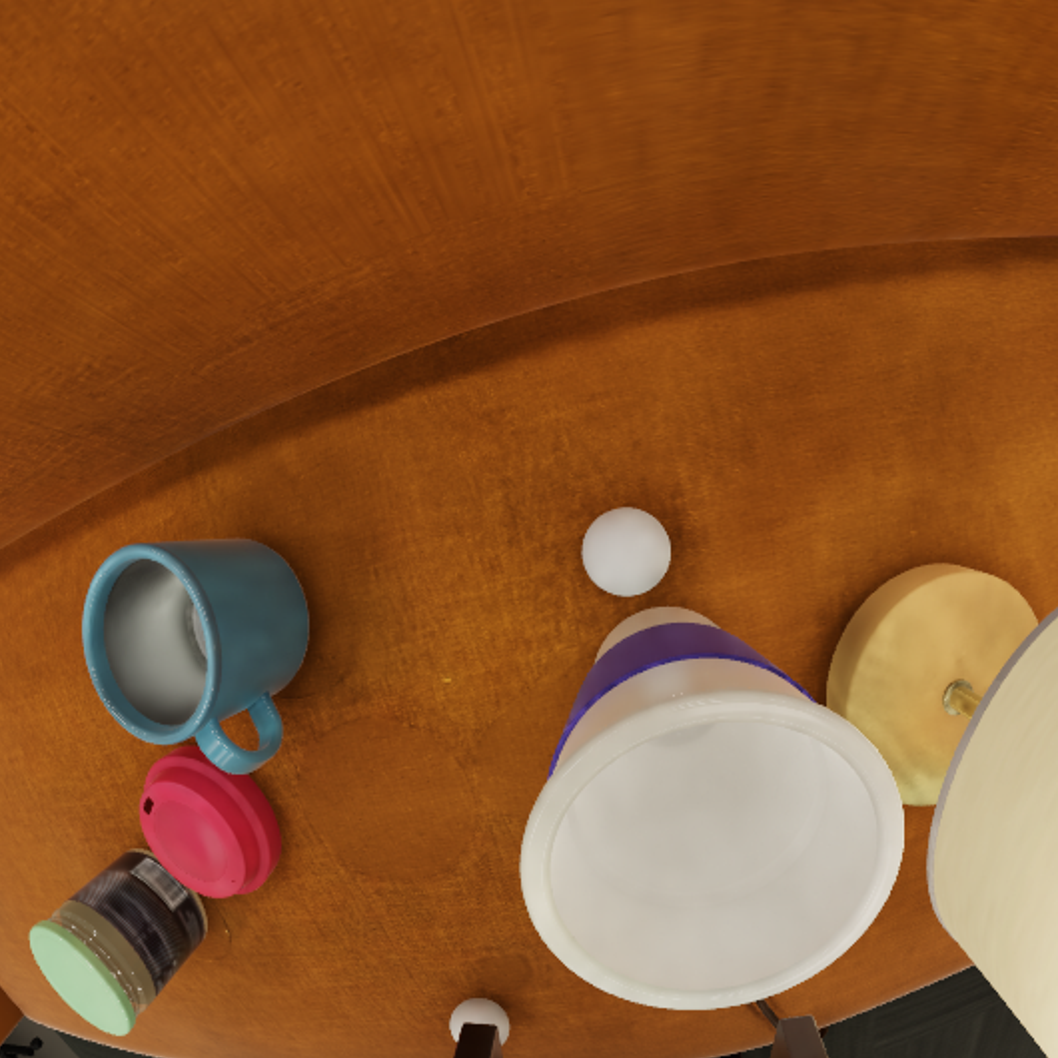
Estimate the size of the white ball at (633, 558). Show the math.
True size: about 3.6 cm
Edges: (595, 520), (657, 582)
Size in the image = sqrt((657 - 595)^2 + (582 - 520)^2) = 88 px
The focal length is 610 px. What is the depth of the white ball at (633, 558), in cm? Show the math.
Depth = focal length * true size / size in the image = 610 * 3.6 / 88 = 25.0 cm
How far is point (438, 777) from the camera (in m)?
0.294
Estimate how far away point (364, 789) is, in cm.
29.4
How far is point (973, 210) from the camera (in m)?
0.181
